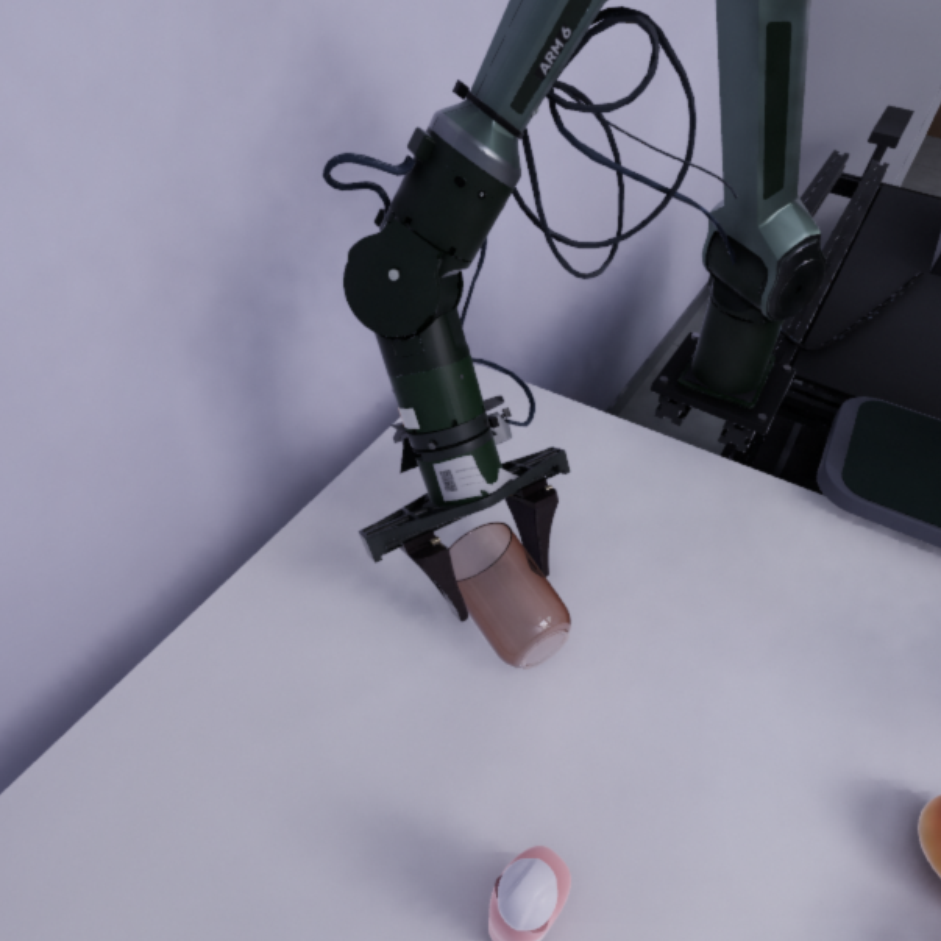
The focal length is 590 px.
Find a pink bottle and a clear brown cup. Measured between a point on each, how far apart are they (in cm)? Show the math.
Pink bottle: pixel (514, 924), depth ≈ 26.5 cm
Clear brown cup: pixel (503, 593), depth ≈ 42.8 cm
Difference across the image ≈ 12.3 cm
Depth difference = 42.8 - 26.5 = 16.3 cm
Distance = sqrt(difference across the image^2 + depth difference^2) = sqrt(12.3^2 + 16.3^2) = 20.4 cm
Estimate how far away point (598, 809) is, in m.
0.398
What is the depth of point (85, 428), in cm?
43.1
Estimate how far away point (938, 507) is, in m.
0.554
